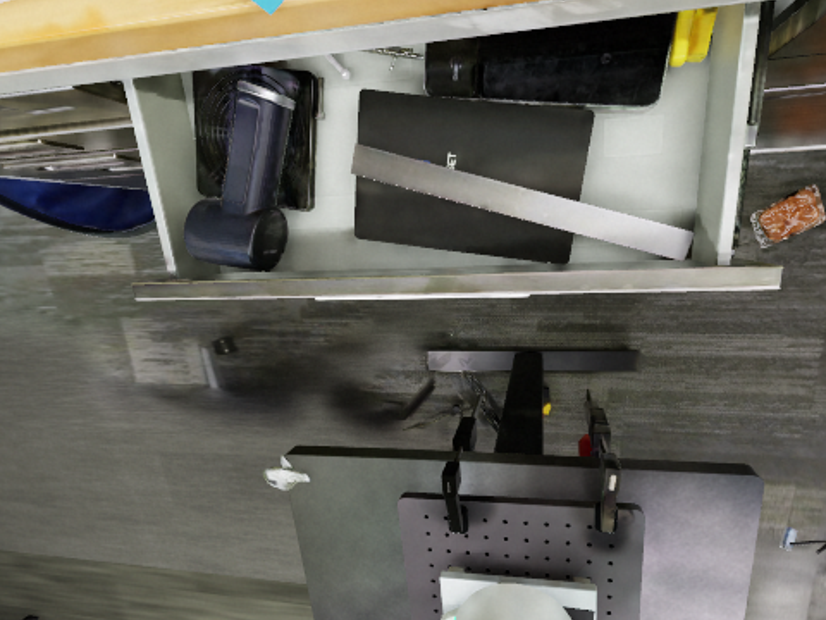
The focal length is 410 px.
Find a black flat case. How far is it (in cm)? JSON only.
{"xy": [456, 124], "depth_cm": 35.0}
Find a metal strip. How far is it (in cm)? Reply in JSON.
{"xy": [424, 171], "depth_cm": 36.0}
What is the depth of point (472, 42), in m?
0.344
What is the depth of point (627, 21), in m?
0.322
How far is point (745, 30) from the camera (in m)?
0.283
